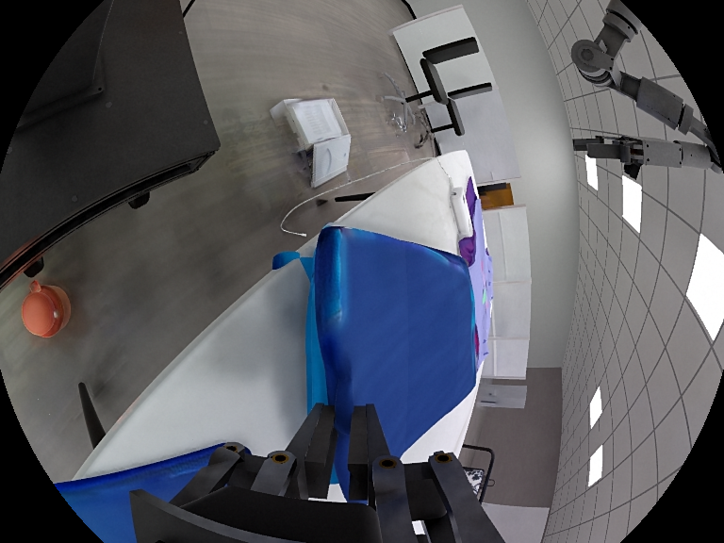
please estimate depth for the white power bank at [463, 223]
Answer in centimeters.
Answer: 59.9 cm.
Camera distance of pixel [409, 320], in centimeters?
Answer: 24.4 cm.
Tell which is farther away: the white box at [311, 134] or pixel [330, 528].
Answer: The white box at [311, 134].
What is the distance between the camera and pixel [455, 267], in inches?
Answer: 14.1 in.
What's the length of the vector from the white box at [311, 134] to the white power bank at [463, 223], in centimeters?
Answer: 88.8 cm.
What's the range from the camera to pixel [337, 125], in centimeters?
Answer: 127.5 cm.
